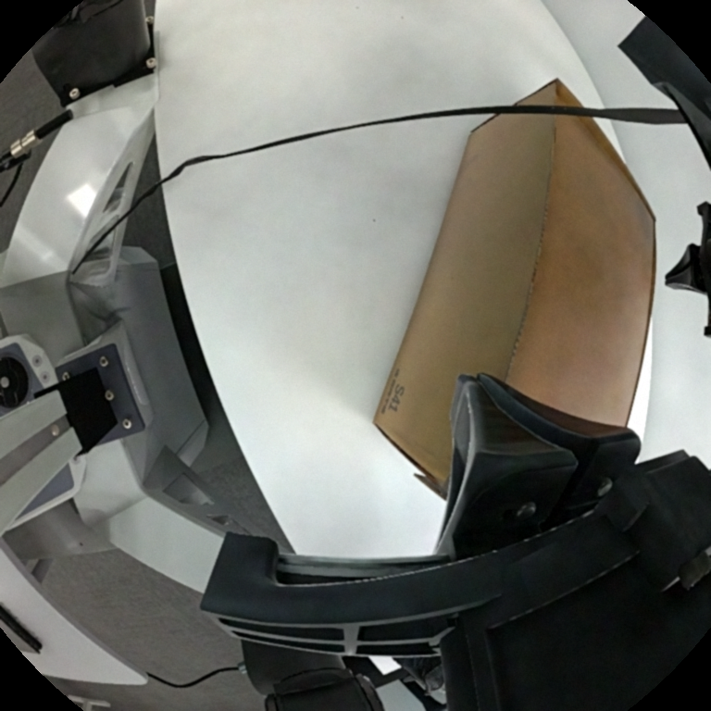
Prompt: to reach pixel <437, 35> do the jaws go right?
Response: yep

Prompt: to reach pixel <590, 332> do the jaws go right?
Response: yep

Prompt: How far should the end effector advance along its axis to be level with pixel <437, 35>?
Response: 10.4 in

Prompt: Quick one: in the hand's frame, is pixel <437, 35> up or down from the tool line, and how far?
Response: 13.1 in up

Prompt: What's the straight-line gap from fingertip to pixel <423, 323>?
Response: 4.7 in

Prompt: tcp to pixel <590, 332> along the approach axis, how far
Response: 2.3 in

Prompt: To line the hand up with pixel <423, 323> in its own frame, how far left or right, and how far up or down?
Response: 0.1 in right, 0.4 in down

